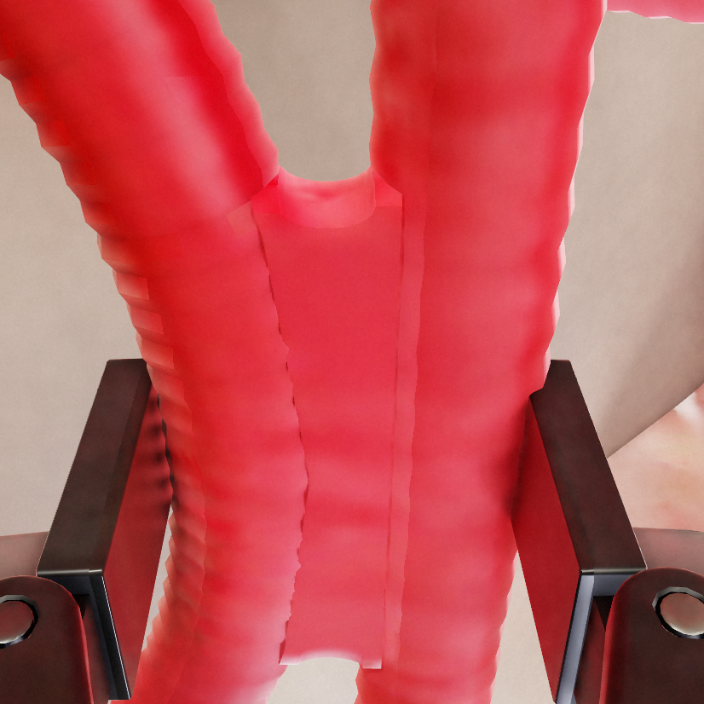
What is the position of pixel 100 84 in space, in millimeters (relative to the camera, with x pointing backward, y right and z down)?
(-89, -24, -26)

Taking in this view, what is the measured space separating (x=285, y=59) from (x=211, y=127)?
0.32 m

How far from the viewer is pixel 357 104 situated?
43.2 cm

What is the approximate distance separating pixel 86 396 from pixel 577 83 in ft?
1.15

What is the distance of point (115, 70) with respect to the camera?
0.292 ft

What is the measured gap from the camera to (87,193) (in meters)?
0.10

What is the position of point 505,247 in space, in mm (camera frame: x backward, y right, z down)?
(-101, 16, -11)

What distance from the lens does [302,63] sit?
402mm

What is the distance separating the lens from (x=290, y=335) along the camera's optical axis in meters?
0.11

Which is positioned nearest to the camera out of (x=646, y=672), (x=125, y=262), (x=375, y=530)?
(x=646, y=672)

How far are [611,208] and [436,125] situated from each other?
1.766ft

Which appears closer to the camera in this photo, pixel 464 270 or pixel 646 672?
pixel 646 672

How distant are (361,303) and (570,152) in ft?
0.09

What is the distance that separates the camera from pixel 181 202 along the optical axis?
97 millimetres

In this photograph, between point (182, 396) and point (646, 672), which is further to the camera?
point (182, 396)

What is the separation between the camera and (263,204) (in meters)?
0.10

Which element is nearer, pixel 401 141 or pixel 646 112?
pixel 401 141

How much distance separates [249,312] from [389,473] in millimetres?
31

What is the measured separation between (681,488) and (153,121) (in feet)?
2.34

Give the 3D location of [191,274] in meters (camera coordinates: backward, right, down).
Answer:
(-0.102, -0.018, -0.009)

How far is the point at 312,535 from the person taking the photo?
128 mm

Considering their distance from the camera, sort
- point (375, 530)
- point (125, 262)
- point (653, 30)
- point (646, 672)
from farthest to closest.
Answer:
point (653, 30), point (375, 530), point (125, 262), point (646, 672)

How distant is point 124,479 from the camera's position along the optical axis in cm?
10.3
